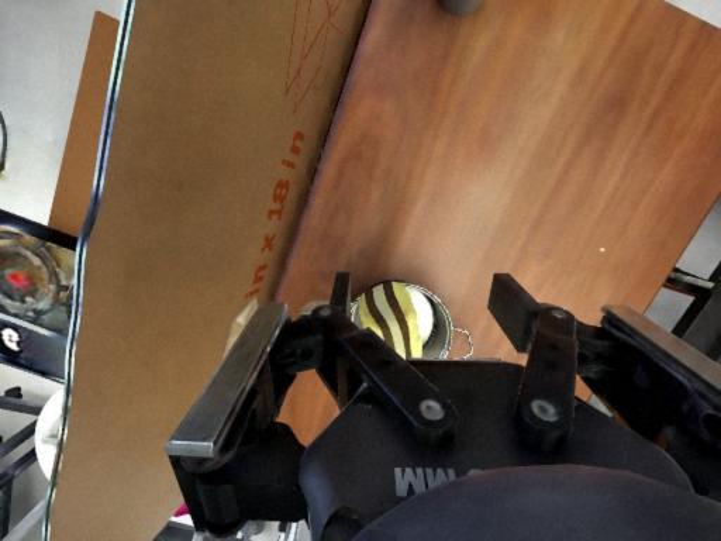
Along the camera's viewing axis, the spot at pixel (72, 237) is 413 mm out.
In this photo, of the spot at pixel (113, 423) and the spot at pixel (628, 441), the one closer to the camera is the spot at pixel (628, 441).
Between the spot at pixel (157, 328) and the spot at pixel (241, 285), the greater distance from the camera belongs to the spot at pixel (241, 285).
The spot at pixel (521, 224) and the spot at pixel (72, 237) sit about 540 mm from each other.
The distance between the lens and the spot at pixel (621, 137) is 269 mm.
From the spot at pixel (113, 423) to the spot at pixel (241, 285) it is 123 mm.
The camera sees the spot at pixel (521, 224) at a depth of 287 mm.
